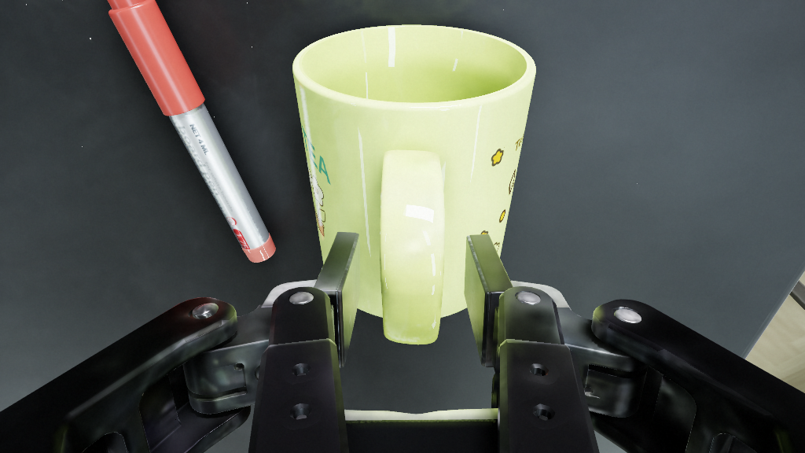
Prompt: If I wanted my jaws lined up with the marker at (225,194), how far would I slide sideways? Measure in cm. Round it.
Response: 9 cm left

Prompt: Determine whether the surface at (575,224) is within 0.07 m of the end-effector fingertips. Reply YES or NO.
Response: NO

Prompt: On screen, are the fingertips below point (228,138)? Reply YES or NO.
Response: YES

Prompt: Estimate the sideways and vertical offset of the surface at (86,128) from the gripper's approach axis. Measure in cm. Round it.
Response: 16 cm left, then 3 cm up

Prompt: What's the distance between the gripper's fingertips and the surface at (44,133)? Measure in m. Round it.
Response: 0.21 m

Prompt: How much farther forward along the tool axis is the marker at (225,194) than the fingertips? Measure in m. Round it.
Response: 0.09 m

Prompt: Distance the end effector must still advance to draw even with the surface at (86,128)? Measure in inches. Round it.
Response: 4 in

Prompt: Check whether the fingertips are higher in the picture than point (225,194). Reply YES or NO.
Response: NO

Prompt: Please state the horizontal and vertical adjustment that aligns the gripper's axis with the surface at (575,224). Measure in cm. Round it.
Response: 10 cm right, then 3 cm down

